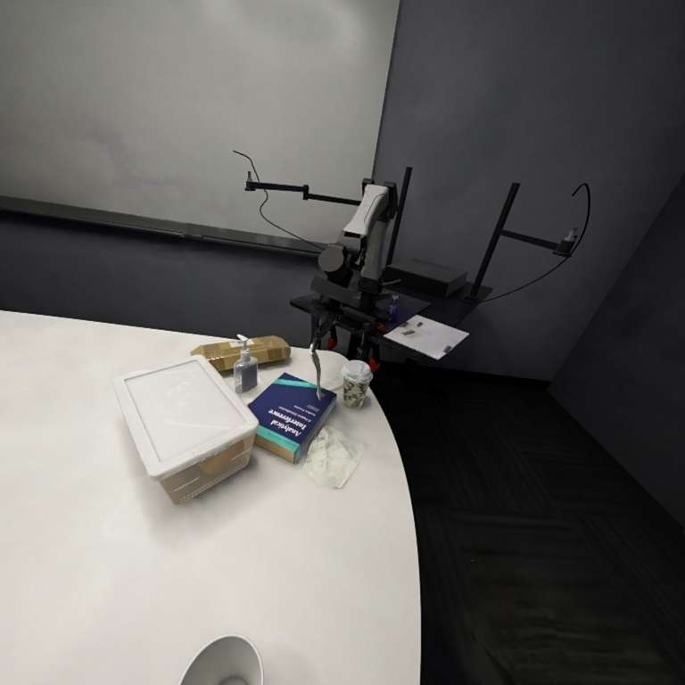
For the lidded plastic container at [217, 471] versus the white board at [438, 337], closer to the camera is the lidded plastic container.
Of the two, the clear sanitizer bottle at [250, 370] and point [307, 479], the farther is the clear sanitizer bottle at [250, 370].
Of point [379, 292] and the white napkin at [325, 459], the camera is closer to the white napkin at [325, 459].
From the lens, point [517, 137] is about 61.0 inches away.
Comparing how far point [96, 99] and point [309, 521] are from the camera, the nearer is point [309, 521].
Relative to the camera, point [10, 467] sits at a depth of 21.8 inches.
